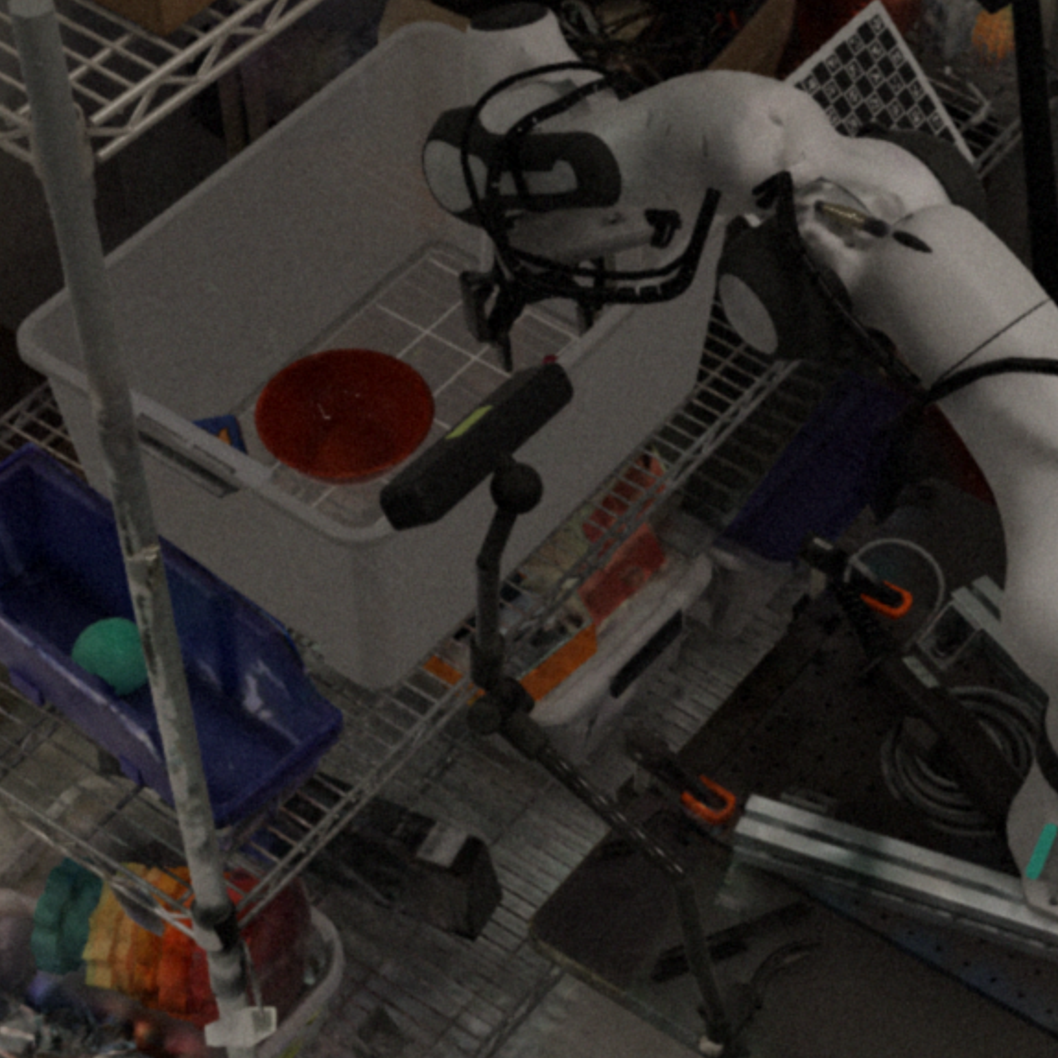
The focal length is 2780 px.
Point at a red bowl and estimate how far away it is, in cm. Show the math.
Location: (332, 417)
Edges: (254, 417), (434, 417)
Size in the image = 434 − 254 = 180 px
Real size ≈ 16.0 cm
Distance = focal length × real size / size in the image = 2780 × 16.0 / 180 = 247.1 cm
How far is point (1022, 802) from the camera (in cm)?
219.8
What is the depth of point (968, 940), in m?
2.202
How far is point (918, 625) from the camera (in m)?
2.415
